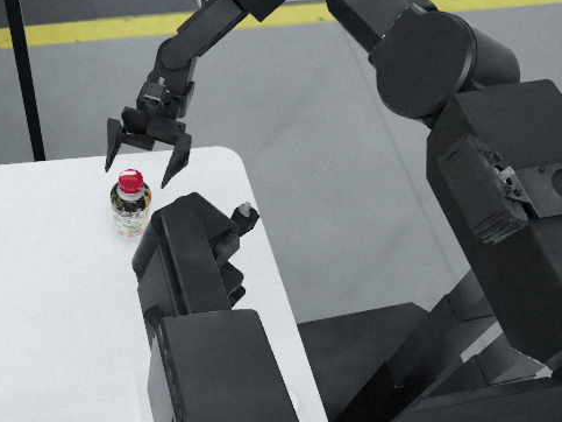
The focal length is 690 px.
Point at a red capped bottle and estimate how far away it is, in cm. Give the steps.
Location: (132, 219)
Opposite edges: (110, 209), (151, 209)
Size in the image = 151 - 110 = 41 px
Real size ~ 6.5 cm
Distance from the camera = focal length * real size / size in the image = 690 * 6.5 / 41 = 109.4 cm
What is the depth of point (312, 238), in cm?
207.4
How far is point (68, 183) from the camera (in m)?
1.209
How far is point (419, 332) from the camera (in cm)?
111.1
